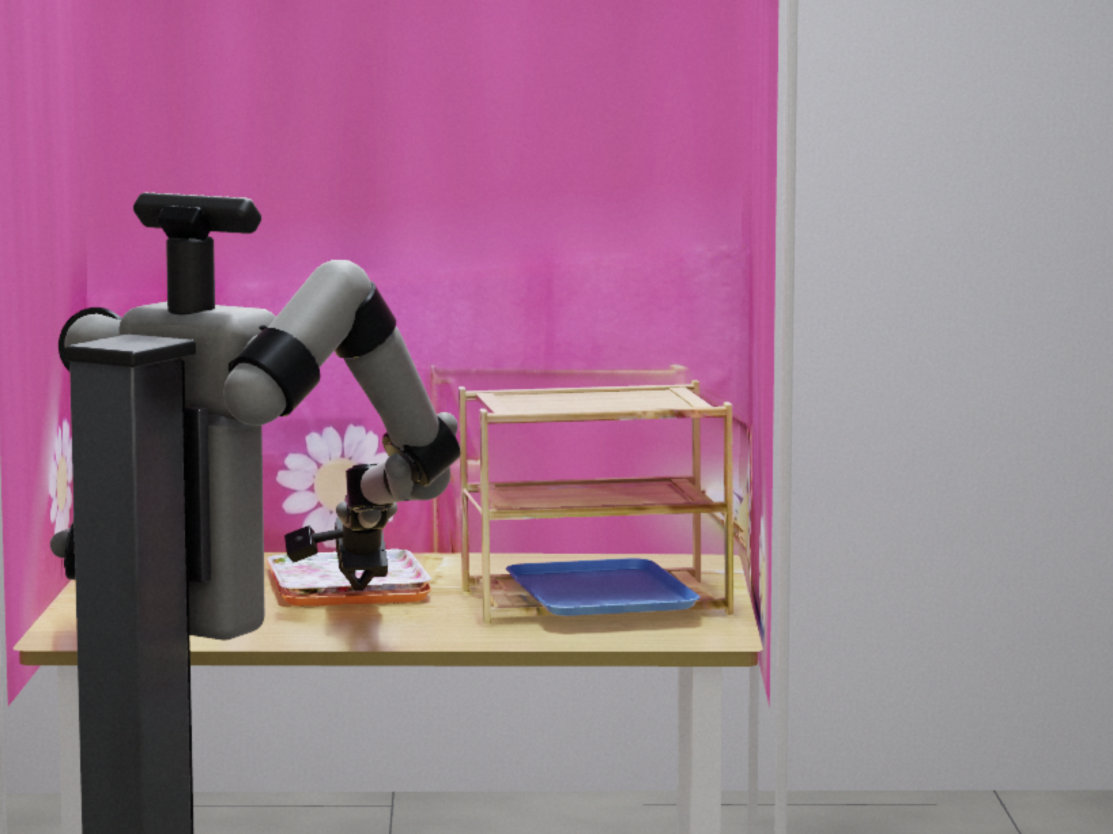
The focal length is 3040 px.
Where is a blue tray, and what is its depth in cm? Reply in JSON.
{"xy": [641, 576], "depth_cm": 451.0}
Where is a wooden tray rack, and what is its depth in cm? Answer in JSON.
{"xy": [585, 408], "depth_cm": 436.2}
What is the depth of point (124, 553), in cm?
371.3
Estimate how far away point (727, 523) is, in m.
4.344
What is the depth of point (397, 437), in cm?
390.5
